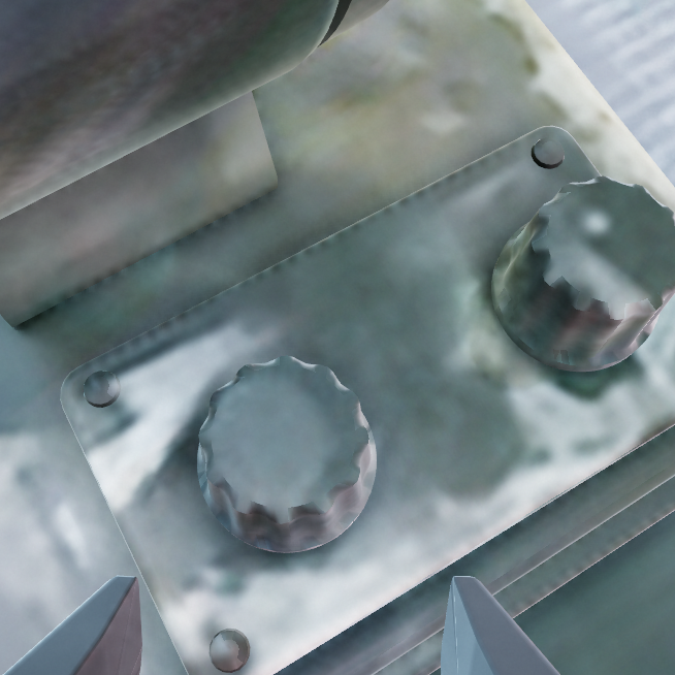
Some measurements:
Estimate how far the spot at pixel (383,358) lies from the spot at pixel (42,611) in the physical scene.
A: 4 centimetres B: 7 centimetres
B
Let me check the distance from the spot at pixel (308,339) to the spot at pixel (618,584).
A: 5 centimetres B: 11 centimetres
B
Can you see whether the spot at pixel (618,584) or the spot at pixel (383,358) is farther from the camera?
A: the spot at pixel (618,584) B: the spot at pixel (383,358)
A
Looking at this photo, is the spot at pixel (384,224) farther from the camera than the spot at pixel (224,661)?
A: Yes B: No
A
